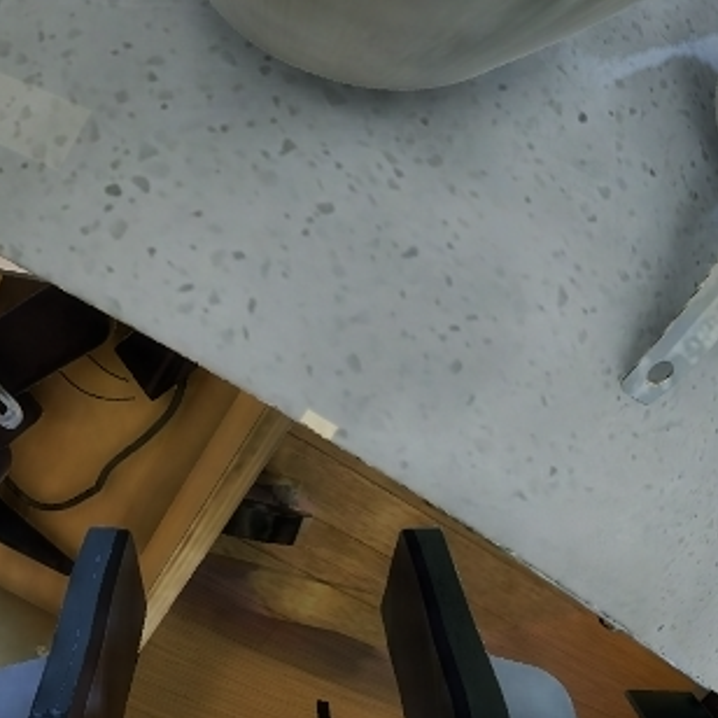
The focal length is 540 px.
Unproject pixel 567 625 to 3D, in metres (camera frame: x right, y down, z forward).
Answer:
(0.647, 0.733, 1.370)

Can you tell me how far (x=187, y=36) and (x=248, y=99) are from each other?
0.069 ft

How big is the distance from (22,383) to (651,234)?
0.26 metres

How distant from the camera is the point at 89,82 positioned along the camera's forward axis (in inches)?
4.00

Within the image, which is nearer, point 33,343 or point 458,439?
point 458,439

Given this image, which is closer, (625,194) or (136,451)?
(625,194)

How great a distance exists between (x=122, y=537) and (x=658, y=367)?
0.15m

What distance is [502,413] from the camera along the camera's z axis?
137mm

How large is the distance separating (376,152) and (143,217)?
0.176 feet

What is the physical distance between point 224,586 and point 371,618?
383mm

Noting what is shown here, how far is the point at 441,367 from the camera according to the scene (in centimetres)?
13.1

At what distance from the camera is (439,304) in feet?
0.42

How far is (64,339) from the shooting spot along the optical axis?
0.22 m

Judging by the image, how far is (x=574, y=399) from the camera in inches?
5.52

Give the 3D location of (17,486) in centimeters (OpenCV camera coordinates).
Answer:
(-19.8, 6.9, 26.2)

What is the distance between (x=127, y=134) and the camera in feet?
0.35

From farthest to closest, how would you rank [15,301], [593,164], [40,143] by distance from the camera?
[15,301] → [593,164] → [40,143]

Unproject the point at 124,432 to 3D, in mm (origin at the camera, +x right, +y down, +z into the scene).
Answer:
(-127, 38, 271)

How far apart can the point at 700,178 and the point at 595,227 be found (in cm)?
4.5

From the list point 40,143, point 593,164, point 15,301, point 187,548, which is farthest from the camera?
point 15,301

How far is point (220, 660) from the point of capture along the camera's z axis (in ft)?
3.91

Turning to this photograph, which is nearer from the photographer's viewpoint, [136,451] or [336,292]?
[336,292]

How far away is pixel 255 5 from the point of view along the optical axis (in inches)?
3.07
